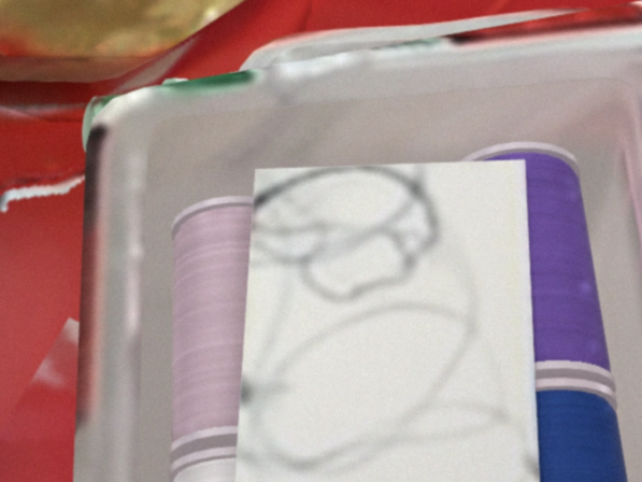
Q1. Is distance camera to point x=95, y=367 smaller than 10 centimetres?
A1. No

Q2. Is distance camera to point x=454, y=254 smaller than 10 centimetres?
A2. No

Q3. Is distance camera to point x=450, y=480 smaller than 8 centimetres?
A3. No

